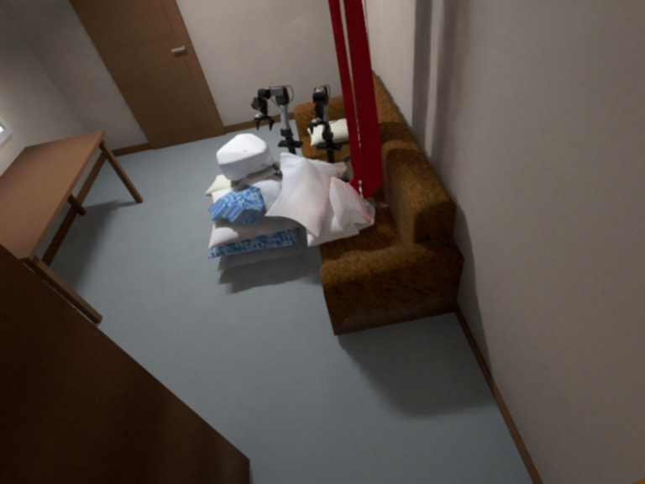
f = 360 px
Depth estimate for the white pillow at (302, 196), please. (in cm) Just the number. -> 238
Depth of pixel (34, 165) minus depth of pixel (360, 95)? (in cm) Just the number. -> 83
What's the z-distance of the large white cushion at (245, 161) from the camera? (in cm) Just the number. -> 257
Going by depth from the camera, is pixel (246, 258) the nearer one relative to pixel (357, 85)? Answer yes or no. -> No
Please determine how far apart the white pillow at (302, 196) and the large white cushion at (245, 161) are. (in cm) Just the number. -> 53
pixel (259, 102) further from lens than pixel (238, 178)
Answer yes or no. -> No
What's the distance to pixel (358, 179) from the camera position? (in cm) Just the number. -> 227
